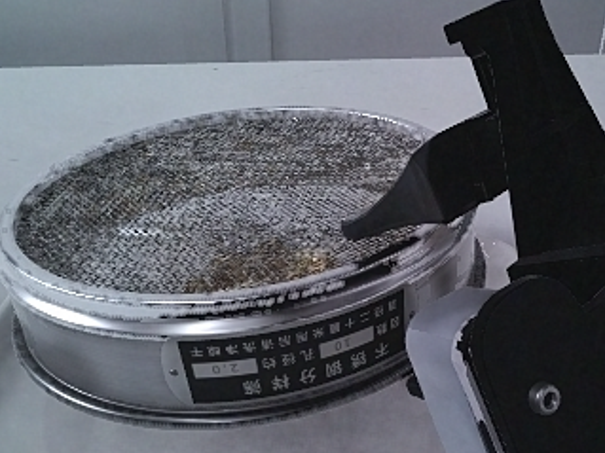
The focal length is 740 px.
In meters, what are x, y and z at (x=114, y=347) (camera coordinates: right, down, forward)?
(-0.061, 0.040, 0.253)

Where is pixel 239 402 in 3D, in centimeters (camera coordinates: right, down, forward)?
(-2.1, 6.0, 25.3)

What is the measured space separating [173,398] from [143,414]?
1.2 cm

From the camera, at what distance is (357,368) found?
257 mm

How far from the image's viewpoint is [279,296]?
239mm

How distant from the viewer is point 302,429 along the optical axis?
0.305 metres

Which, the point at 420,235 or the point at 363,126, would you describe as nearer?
the point at 420,235

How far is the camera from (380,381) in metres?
0.259

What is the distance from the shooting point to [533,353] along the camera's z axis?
0.417 ft

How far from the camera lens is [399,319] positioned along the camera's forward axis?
0.258m

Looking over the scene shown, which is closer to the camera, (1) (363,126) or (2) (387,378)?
(2) (387,378)

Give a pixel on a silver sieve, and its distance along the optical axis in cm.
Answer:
(359, 325), 24.9 cm

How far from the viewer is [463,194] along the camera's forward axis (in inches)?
8.11

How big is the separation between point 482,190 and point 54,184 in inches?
8.58

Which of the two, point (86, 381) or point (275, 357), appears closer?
point (275, 357)

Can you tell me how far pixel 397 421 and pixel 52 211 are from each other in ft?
0.551

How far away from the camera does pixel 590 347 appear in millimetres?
131
